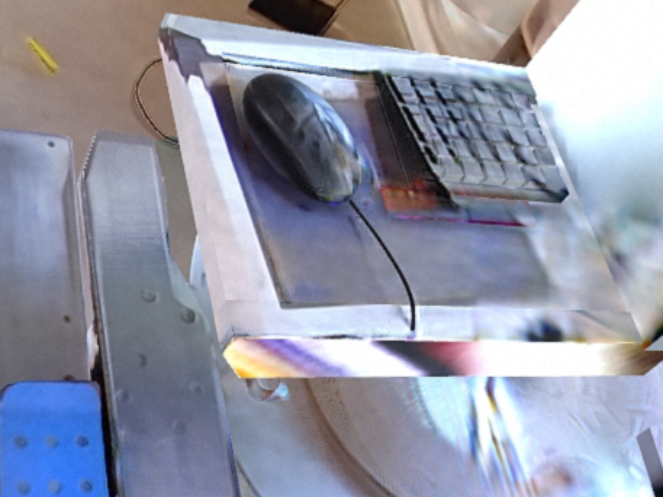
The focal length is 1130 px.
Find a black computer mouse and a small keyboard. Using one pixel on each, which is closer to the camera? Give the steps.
Black computer mouse: pixel (331, 176), depth ~ 74.7 cm
Small keyboard: pixel (440, 126), depth ~ 82.9 cm
Depths: 74.7 < 82.9
Closer to the camera: black computer mouse
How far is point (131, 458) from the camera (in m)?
0.907
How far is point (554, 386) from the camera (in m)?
1.230
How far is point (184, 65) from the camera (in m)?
0.770
